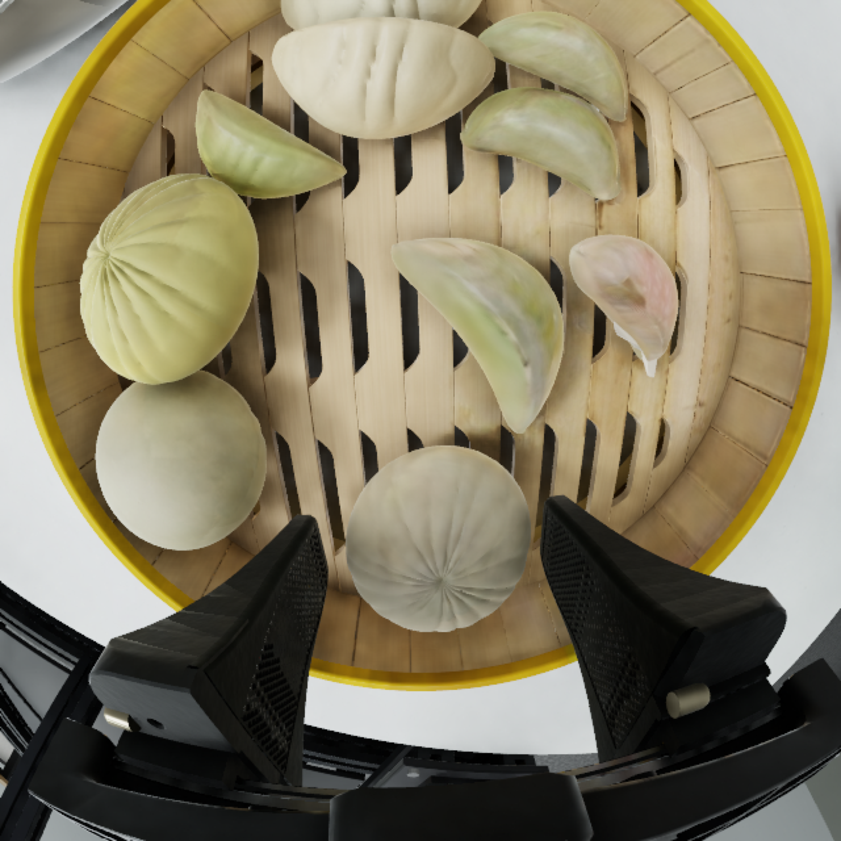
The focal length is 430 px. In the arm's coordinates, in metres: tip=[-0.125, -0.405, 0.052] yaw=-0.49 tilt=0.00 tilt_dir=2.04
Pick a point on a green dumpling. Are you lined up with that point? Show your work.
Green dumpling: at (595, 78)
Going straight down, the gripper lands at: (429, 500)
Gap right in the picture ≈ 0.051 m
Gap up in the picture ≈ 0.123 m
Picture right, in the arm's axes = (cos(yaw), sin(yaw)) = (cos(-0.49), sin(-0.49)) = (0.882, -0.471)
Picture up, in the arm's axes = (-sin(yaw), cos(yaw)) = (0.471, 0.882)
Move = gap right · picture right + gap up · picture up = 0.051 · (0.882, -0.471) + 0.123 · (0.471, 0.882) = (0.103, 0.084) m
New position = tip + move = (-0.125, -0.405) + (0.103, 0.084) = (-0.022, -0.321) m
Distance to move = √(0.103² + 0.084²) = 0.133 m
Lined up (within 0.02 m)? 0.133 ≥ 0.02, so no
